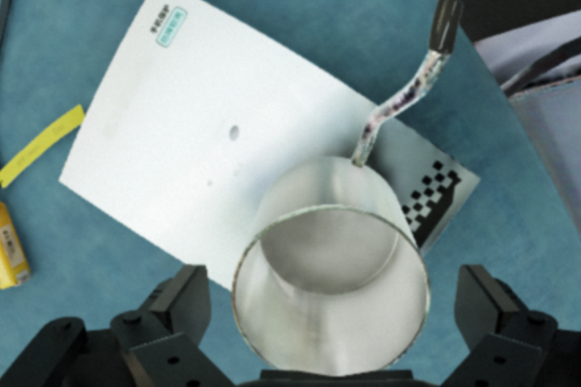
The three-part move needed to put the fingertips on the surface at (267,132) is 3 cm to the left, 5 cm up and 6 cm forward.
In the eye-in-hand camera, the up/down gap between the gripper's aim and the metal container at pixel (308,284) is 3 cm down.
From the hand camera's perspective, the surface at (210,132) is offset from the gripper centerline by 5 cm up.
